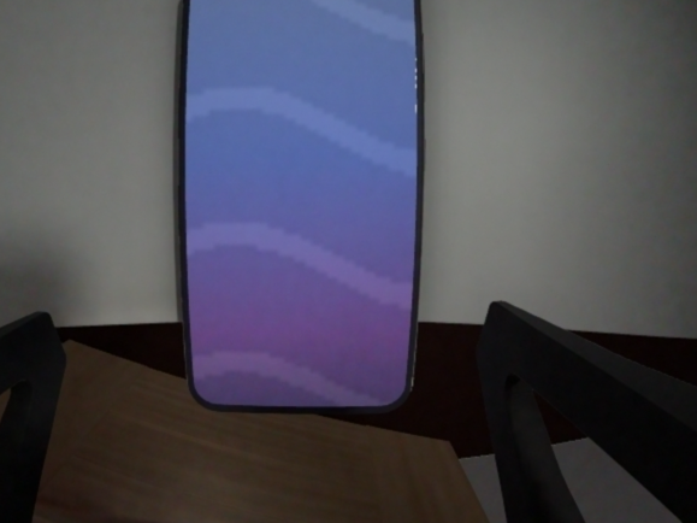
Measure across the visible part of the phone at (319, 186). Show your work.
Physical size ≈ 6.8 cm
Endpoints: (178, 186), (423, 186)
Apparent size = 423 - 178 = 245 px
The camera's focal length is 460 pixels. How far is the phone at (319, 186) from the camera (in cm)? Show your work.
Depth = focal length * physical size / apparent size = 460 * 6.8 / 245 = 12.8 cm
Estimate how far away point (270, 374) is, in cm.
13.2
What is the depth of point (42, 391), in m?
0.080
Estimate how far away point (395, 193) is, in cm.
12.3
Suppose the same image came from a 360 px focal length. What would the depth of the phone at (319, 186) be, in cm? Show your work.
Depth = focal length * physical size / apparent size = 360 * 6.8 / 245 = 10.0 cm
